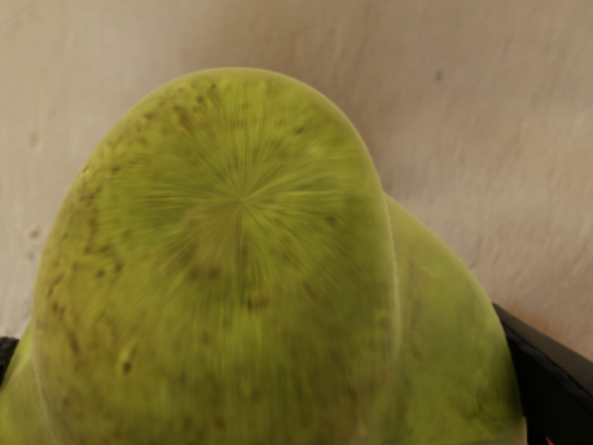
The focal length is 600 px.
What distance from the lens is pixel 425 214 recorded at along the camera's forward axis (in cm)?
14.7

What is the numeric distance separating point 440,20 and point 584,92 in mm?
40

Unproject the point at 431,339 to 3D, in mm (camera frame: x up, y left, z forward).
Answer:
(-11, -13, 60)

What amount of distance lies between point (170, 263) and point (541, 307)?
0.471 ft

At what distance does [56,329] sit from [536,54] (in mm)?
133

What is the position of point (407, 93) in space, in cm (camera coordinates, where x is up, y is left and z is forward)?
(3.0, -2.6, 13.9)

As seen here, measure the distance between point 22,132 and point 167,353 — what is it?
0.118m

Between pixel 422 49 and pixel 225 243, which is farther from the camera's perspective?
pixel 422 49

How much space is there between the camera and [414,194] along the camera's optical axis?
0.146 metres

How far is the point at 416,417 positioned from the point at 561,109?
0.112 meters

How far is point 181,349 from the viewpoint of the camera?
3.2 centimetres

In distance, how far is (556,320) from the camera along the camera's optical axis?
0.521 feet

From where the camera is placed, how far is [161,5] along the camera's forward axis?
128 millimetres

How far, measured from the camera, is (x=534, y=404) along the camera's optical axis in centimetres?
7.8

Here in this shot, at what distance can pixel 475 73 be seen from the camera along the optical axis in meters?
0.139

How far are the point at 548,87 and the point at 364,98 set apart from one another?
0.044 m

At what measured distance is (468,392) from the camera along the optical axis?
66 mm

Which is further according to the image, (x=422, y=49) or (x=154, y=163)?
(x=422, y=49)

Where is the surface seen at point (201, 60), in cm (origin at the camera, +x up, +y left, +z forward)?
(3.6, 2.1, 13.2)

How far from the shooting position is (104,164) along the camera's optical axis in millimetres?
39
